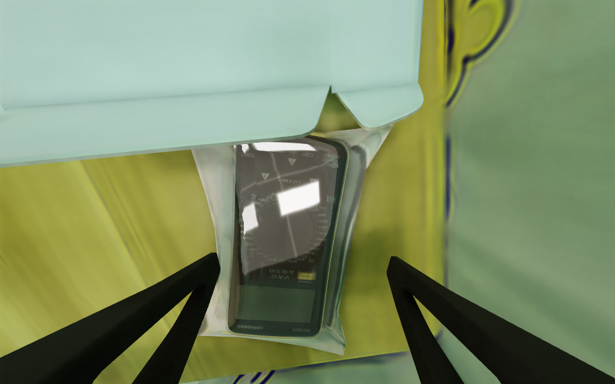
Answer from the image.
For the spot at column 251, row 107 and the spot at column 383, row 342, which is farther from the camera? The spot at column 383, row 342.
What's the z-distance of the spot at column 346, row 73 from the camera? 3.8 inches.
Which is closer to where the photo was taken from, the spot at column 141, row 217 or the spot at column 407, row 107? The spot at column 407, row 107.
